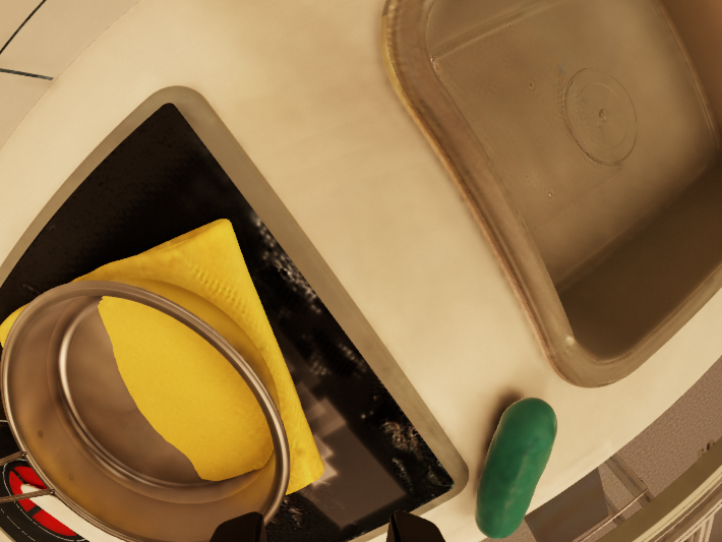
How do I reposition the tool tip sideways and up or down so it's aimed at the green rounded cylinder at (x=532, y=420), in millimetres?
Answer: right 72 millimeters; up 10 millimeters
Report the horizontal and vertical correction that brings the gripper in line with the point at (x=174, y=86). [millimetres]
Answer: left 48 millimeters; up 119 millimeters
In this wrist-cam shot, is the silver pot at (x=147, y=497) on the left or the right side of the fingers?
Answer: left
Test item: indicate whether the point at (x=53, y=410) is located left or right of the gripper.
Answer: left
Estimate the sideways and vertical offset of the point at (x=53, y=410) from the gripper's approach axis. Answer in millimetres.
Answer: left 104 millimeters; up 12 millimeters
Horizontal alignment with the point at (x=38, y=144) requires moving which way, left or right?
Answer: left
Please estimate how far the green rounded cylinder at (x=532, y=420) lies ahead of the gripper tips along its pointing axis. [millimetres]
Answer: 36 millimeters
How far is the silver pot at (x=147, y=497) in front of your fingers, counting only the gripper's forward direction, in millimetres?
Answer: 34 millimeters
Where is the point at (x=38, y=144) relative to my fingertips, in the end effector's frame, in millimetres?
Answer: left 108 millimeters; up 110 millimeters; forward 54 millimeters
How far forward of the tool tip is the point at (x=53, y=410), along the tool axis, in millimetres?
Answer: 33 millimeters
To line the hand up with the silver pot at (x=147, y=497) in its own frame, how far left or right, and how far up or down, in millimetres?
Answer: left 73 millimeters; down 27 millimeters
